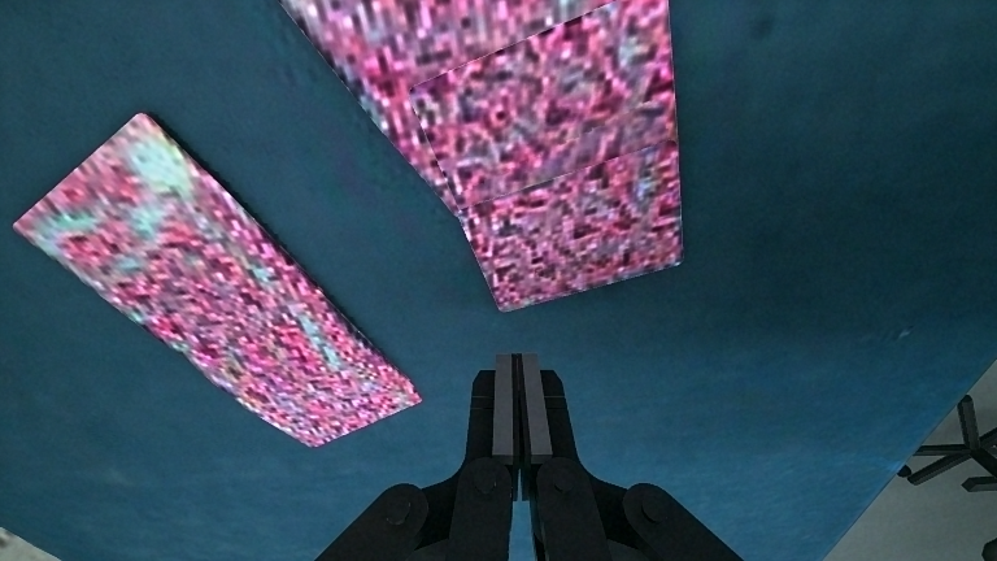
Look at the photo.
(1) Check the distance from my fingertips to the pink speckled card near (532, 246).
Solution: 6.2 cm
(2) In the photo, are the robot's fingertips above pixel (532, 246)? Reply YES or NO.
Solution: NO
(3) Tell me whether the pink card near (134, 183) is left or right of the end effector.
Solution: Left
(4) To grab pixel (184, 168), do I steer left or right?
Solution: Left
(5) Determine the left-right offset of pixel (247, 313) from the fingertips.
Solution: 12.7 cm to the left
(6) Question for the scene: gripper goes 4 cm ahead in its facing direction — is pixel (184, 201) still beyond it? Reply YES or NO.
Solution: YES
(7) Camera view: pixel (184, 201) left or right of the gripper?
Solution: Left
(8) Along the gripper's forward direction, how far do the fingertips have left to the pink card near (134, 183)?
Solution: 5.7 cm
